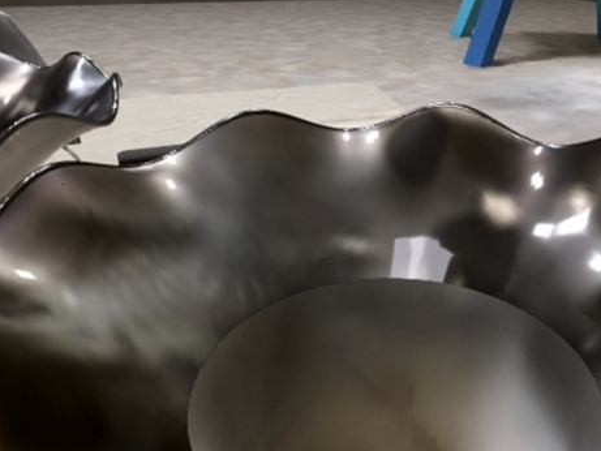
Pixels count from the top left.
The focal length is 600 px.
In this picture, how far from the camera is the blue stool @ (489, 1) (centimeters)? The camera is separated from the blue stool @ (489, 1) by 162.0 cm.
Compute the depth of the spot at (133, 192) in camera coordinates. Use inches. Seen from the camera, the spot at (133, 192) lies at a depth of 3.6 in.
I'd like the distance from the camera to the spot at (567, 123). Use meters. The depth of the spot at (567, 123) is 1.152 m.
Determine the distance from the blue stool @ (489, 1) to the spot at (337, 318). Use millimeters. The estimated distance from the spot at (337, 318) to the blue stool @ (489, 1) is 1723 mm.
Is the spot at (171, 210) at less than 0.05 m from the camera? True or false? false
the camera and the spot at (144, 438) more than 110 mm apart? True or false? false
